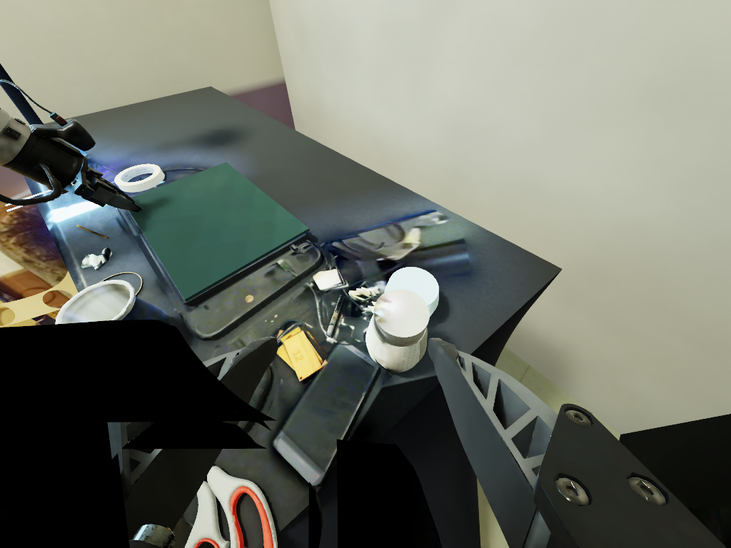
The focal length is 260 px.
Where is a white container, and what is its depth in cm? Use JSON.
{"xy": [397, 338], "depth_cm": 29.1}
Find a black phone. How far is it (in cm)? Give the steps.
Pixel: (303, 436)
Endpoints: (301, 394), (349, 426)
Apparent size = sqrt((349 - 301)**2 + (426 - 394)**2) = 58 px
Real size ~ 7.4 cm
Distance from the camera = focal length * real size / apparent size = 260 * 7.4 / 58 = 33.2 cm
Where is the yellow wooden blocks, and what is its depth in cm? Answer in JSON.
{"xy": [307, 356], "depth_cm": 37.2}
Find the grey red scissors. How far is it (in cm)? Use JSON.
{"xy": [224, 486], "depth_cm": 28.0}
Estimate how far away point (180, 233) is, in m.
0.500
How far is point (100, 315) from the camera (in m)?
0.357
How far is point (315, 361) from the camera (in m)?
0.366
